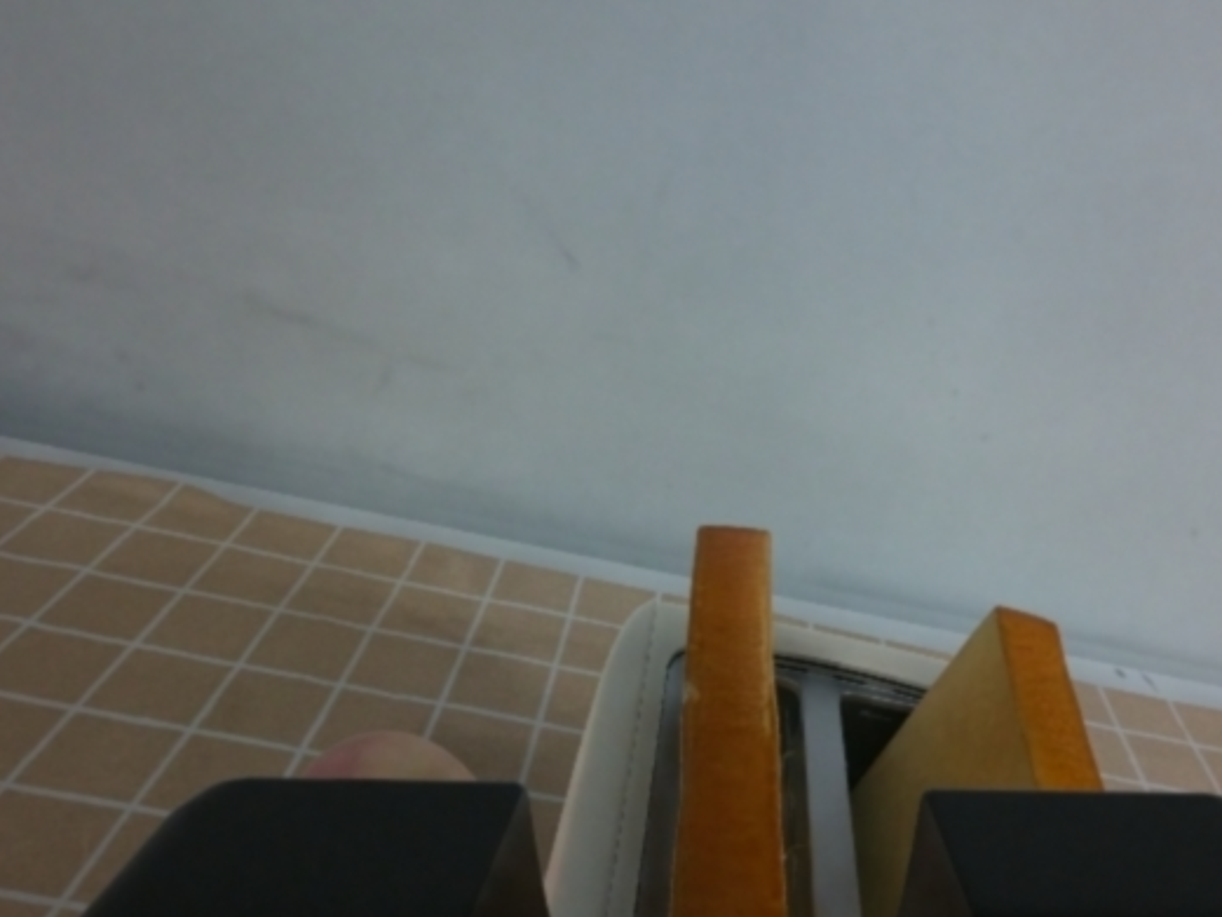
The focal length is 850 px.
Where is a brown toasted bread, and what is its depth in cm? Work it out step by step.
Location: (732, 765)
Edges: (680, 732), (778, 732)
Span in pixels = 778 - 680 = 98 px
Real span ≈ 1.8 cm
Distance = focal length * real span / span in pixels = 850 * 1.8 / 98 = 15.6 cm
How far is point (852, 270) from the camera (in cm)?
44.0
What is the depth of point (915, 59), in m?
0.39
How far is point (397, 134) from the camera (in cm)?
41.4
